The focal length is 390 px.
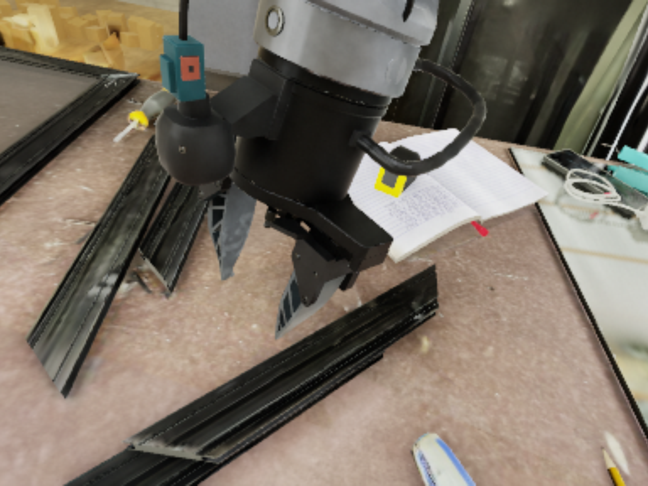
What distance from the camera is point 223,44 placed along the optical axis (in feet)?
2.275

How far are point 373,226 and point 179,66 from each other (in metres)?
0.110

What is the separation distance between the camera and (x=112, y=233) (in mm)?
418

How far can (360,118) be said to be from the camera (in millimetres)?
181

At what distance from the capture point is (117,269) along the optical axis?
386 mm

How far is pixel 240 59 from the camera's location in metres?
0.708

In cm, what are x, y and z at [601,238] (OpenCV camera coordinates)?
(39.1, -0.6, 52.0)

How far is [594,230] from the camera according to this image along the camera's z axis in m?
0.533

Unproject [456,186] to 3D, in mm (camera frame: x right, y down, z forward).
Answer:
(193, -82, 555)

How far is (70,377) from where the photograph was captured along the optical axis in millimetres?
318

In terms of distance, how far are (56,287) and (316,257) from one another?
285mm

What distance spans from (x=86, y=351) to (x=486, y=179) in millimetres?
536

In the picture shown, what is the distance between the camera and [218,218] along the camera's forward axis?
0.901 feet

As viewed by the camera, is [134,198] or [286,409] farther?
[134,198]

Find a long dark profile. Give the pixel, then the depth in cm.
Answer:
[86, 287], 36.7 cm

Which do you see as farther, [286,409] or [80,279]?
[80,279]

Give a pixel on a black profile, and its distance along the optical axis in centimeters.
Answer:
(400, 313), 36.5 centimeters

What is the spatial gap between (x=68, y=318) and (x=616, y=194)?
2.384 feet

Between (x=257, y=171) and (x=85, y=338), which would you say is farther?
(x=85, y=338)
